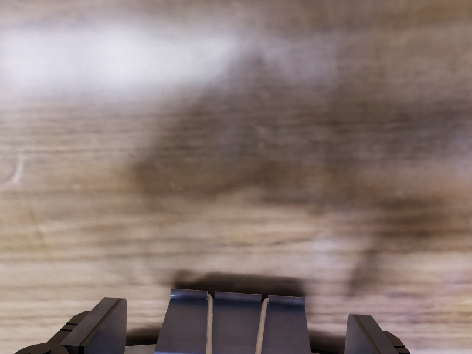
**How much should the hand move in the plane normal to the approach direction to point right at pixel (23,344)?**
The in-plane displacement from the gripper axis to pixel (23,344) amounts to 3.7 inches left and 0.9 inches down.

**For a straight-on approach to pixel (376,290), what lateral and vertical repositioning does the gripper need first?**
2.1 inches right and 0.4 inches up should do it.

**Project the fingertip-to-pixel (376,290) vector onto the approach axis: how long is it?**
Around 0.6 inches to go.

